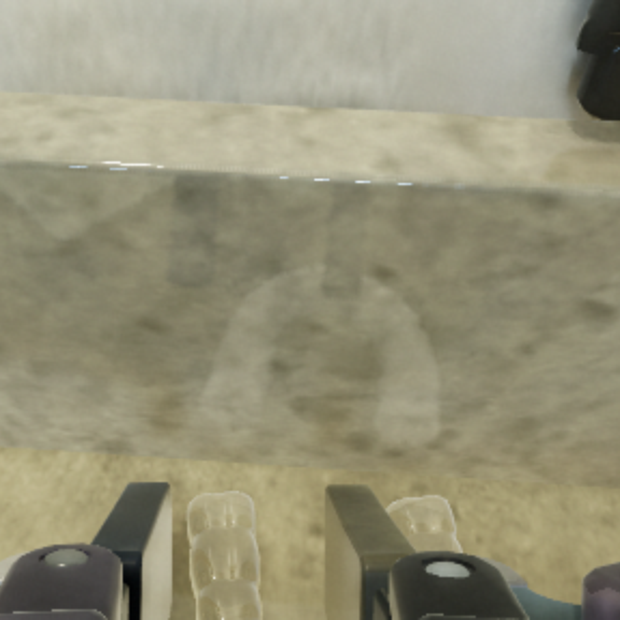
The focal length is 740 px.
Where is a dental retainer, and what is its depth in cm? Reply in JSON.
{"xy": [216, 530], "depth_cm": 14.1}
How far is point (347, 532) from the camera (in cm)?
9.7
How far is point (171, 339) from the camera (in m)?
0.131
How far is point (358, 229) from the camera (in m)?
0.109
